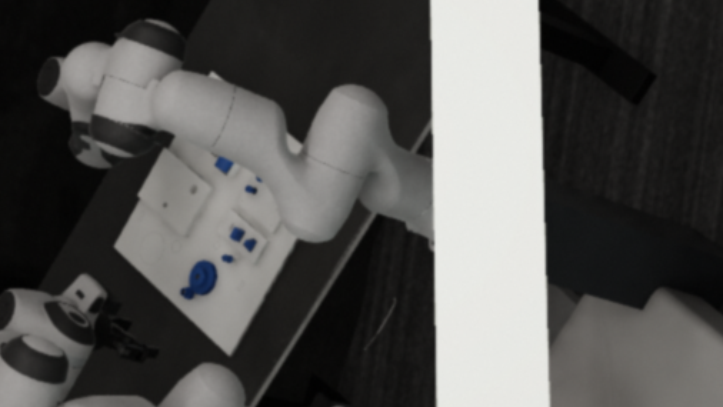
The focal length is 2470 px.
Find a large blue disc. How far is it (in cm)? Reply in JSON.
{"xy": [205, 267], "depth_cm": 443.7}
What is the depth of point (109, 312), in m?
4.207
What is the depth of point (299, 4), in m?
4.442
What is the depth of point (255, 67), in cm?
448.1
